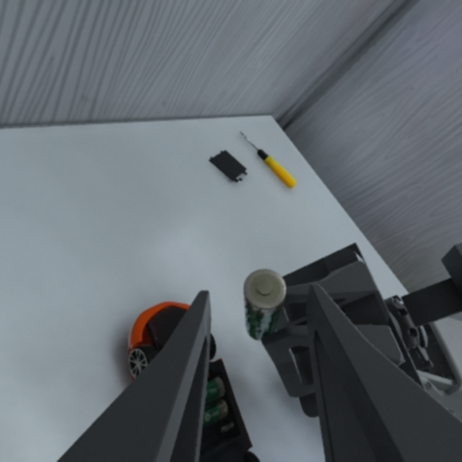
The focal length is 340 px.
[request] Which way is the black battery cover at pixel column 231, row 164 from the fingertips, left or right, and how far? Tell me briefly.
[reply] 2.6 centimetres to the left, approximately.
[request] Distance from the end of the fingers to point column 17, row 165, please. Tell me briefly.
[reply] That's about 28.2 centimetres.
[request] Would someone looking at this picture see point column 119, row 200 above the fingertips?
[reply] Yes.
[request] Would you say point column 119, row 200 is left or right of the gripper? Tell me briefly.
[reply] left
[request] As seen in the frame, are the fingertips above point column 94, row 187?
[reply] No.
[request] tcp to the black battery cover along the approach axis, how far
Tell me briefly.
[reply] Something like 39.8 centimetres.
